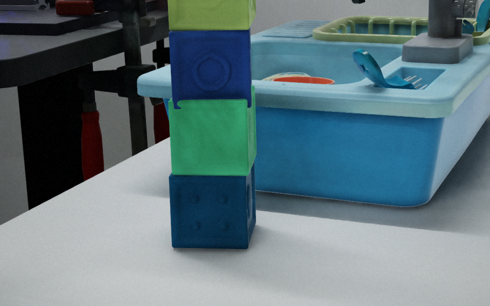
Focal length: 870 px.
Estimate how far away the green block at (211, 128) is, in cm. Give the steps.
Actual size ≈ 5.3 cm
Edges: (211, 99), (213, 175)
Size in pixels = √((213 − 211)² + (175 − 99)²) = 76 px
Distance = focal length × actual size / size in pixels = 870 × 5.3 / 76 = 60.7 cm
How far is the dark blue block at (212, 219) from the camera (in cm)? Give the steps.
Actual size ≈ 5.4 cm
Edges: (211, 175), (214, 248)
Size in pixels = √((214 − 211)² + (248 − 175)²) = 73 px
Distance = focal length × actual size / size in pixels = 870 × 5.4 / 73 = 64.4 cm
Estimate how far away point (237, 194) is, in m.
0.600
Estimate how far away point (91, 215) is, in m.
0.689
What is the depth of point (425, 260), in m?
0.583
